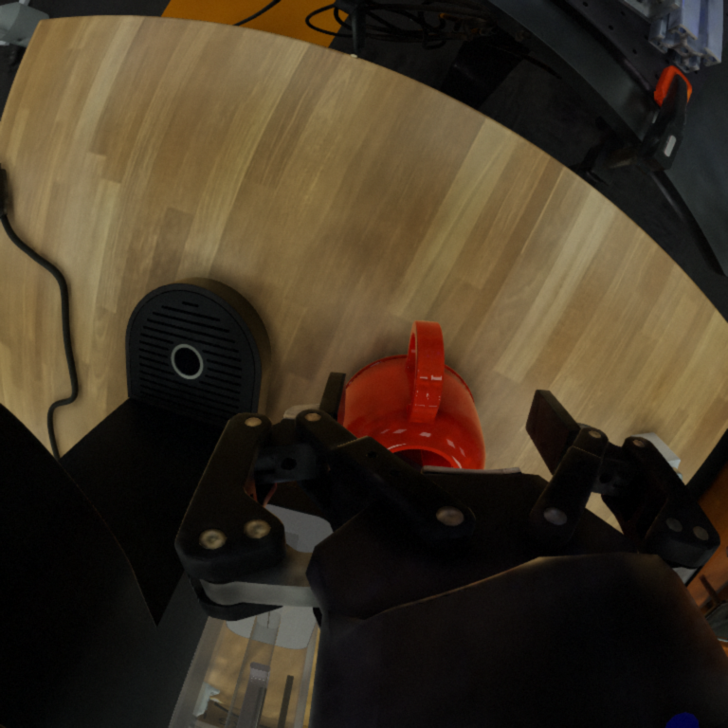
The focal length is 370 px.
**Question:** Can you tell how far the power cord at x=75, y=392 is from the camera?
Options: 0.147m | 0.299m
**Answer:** 0.299m

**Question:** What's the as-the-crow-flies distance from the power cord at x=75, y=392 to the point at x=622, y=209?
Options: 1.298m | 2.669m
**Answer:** 1.298m

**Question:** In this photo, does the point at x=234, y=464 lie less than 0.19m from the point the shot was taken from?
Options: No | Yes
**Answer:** Yes

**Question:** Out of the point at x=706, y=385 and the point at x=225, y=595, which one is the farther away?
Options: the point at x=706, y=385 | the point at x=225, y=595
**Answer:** the point at x=706, y=385

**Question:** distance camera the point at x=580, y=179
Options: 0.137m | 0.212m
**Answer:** 0.212m

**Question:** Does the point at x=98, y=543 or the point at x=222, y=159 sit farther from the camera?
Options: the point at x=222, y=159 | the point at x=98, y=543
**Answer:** the point at x=222, y=159

